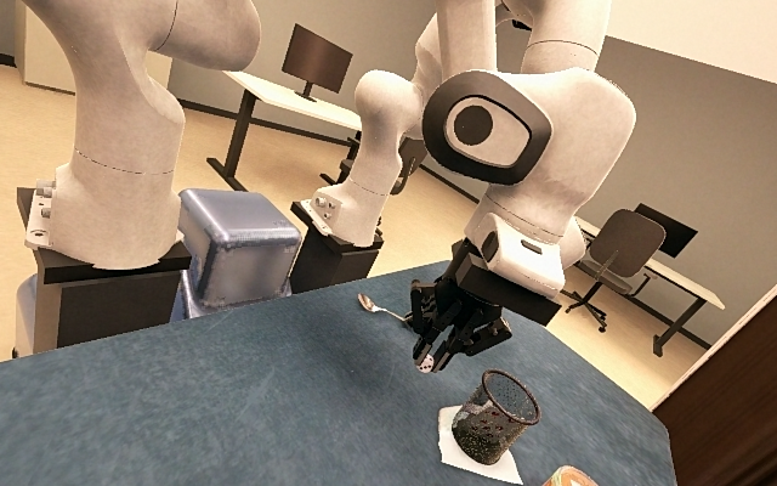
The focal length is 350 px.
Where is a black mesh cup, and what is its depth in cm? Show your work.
Location: (482, 425)
Edge pixels: (460, 448), (523, 385)
Size in the image = sqrt((523 - 460)^2 + (448 - 385)^2) = 89 px
Physical size ≈ 12.7 cm
Depth = focal length * physical size / size in the image = 350 * 12.7 / 89 = 49.9 cm
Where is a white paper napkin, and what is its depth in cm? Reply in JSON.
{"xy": [457, 459], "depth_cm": 47.2}
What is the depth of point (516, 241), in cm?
30.9
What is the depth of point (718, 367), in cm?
102.2
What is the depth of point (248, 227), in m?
0.696
